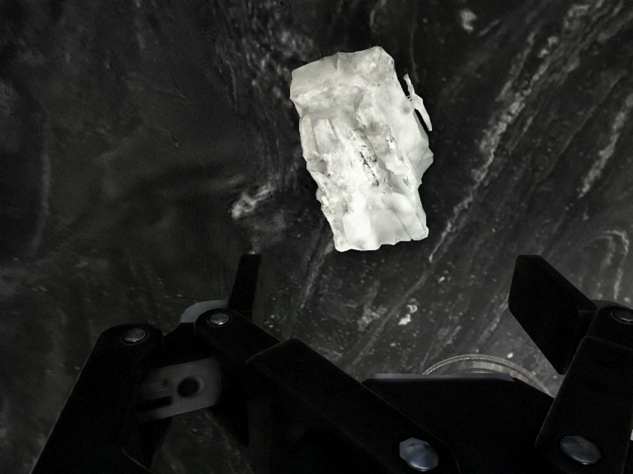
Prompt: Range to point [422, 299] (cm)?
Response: From where the picture was taken, point [422, 299] is about 28.6cm away.

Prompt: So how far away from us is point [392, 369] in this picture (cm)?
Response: Relative to the camera, point [392, 369] sits at a depth of 30.0cm.

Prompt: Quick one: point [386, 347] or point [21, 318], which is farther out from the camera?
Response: Between point [386, 347] and point [21, 318], the one that lies farther from the camera is point [21, 318].

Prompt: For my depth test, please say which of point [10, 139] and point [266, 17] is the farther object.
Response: Given point [10, 139] and point [266, 17], the farther one from the lens is point [10, 139].

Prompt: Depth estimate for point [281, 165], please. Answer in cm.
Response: Point [281, 165] appears at a camera distance of 30.1cm.

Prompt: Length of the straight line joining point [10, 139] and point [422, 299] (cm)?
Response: Measured in 3D, the distance from point [10, 139] to point [422, 299] is 33.9cm.

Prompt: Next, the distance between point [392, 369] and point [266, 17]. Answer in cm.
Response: Point [392, 369] and point [266, 17] sit about 23.5cm from each other.

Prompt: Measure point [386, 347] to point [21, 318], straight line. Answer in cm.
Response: A string stretched from point [386, 347] to point [21, 318] would measure 31.3cm.

